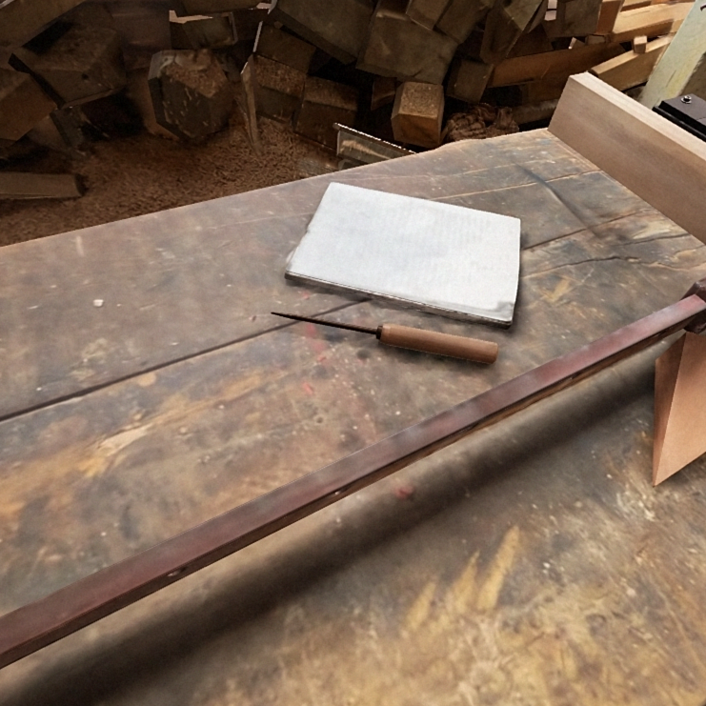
Q1. Compute the norm of the vector from the long light brown wooden plank @ (632, 131) to the white rectangular slab @ (381, 260).
A1. 11.4 in

Q2. Camera distance of the long light brown wooden plank @ (632, 131)?
A2. 18.7 in

Q3. Where along the depth axis is the white rectangular slab @ (381, 260), counting from the camera?
A3. 19.4 in

